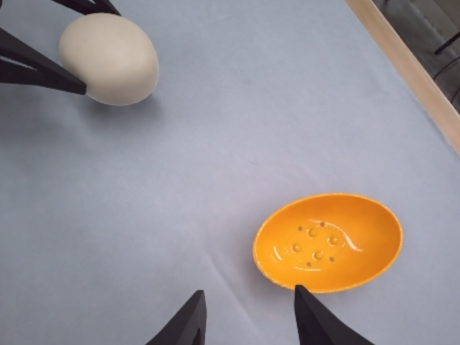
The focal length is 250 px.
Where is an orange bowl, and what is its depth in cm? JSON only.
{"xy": [341, 244], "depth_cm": 23.2}
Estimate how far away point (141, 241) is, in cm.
22.0
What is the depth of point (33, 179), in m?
0.216
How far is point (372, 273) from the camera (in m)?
0.200
